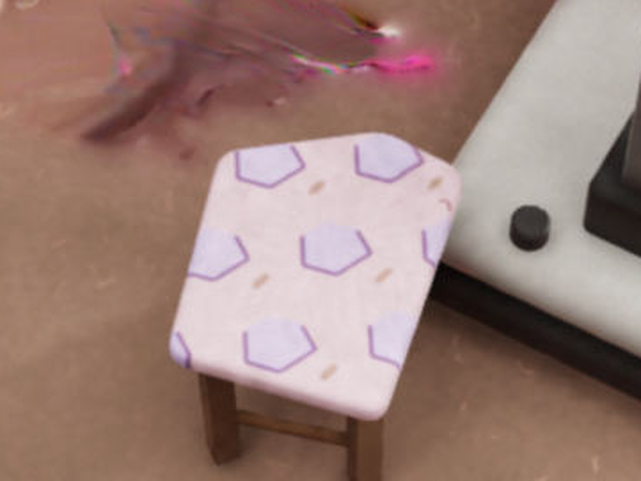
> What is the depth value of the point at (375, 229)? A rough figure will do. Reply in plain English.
The point at (375, 229) is at a depth of 2.3m.
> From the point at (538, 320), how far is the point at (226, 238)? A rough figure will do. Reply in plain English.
The direct distance between the point at (538, 320) and the point at (226, 238) works out to 0.4m.
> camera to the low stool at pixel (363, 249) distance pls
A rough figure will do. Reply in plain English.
From the viewpoint of this photo, the low stool at pixel (363, 249) is 2.2m away.
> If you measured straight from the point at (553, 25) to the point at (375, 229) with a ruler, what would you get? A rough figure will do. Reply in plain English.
Straight-line distance, the point at (553, 25) to the point at (375, 229): 0.4m.
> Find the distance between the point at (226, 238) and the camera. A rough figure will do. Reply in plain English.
The point at (226, 238) appears at a camera distance of 2.2m.
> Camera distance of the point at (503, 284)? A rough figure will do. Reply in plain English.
Along the camera's viewing axis, the point at (503, 284) is 2.4m out.
